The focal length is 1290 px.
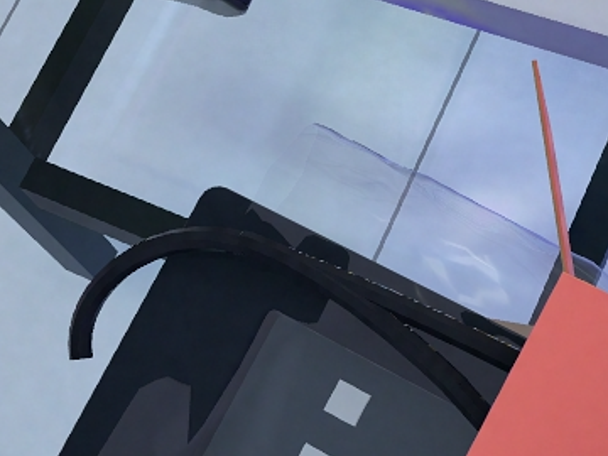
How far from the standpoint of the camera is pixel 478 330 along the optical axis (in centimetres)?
16.9

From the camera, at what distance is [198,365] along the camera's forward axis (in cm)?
18.1

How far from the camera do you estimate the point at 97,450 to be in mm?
182

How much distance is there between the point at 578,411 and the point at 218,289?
2.41 inches

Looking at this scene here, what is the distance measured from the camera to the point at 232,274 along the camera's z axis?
183mm

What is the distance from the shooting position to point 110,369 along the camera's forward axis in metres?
0.184

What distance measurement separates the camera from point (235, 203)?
7.29 inches

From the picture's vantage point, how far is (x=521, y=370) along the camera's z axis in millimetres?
142

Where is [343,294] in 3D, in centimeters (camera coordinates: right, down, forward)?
(0.5, 0.9, 17.3)

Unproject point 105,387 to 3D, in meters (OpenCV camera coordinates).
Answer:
(-0.028, 0.023, 0.183)

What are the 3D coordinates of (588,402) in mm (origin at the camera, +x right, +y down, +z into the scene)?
(31, 19, 139)

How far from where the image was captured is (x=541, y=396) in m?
0.141

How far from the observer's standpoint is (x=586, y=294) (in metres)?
0.142

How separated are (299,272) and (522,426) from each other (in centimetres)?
4.5

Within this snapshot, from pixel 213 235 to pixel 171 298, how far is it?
1.2 centimetres
